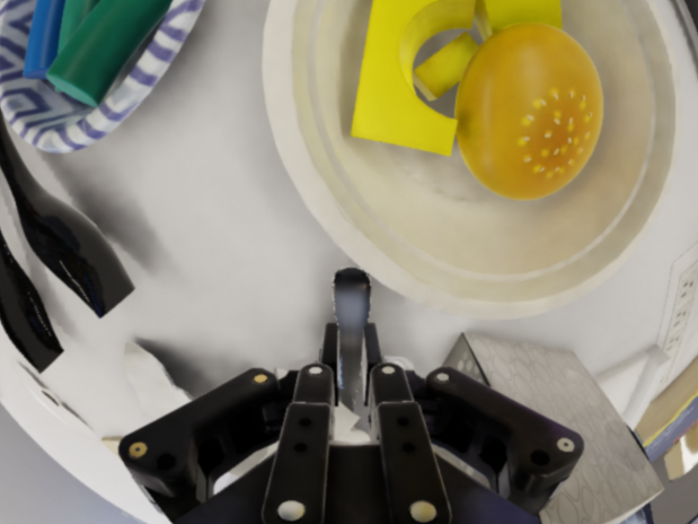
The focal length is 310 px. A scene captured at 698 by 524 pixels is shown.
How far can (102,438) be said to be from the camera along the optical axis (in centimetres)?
24.5

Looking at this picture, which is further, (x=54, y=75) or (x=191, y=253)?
(x=191, y=253)

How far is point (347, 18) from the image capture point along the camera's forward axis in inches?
3.18

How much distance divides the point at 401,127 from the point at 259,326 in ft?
0.437

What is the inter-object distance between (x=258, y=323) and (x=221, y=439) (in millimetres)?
93

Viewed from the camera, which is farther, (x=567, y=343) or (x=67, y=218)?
(x=567, y=343)

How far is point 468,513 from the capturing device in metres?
0.049

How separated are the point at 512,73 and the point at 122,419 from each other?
15.07 inches

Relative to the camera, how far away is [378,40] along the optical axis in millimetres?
73

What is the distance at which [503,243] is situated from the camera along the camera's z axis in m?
0.113

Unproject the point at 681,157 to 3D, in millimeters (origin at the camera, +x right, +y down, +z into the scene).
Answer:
(239, -74, 120)

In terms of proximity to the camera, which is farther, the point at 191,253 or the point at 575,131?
the point at 191,253

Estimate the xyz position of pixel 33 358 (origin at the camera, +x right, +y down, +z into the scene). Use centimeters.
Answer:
(-24.5, 7.6, 14.2)

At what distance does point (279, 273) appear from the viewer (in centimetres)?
15.5

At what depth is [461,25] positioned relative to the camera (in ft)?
0.271

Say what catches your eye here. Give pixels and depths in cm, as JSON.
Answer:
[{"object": "green cylinder", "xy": [138, 15], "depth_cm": 7.1}, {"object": "crumpled white paper", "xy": [160, 396], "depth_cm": 18.1}, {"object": "toy bun", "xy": [503, 119], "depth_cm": 8.2}, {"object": "yellow arch block", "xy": [396, 24], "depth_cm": 7.0}]

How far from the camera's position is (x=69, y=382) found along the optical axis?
20.8 centimetres

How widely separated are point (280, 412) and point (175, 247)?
0.345 ft
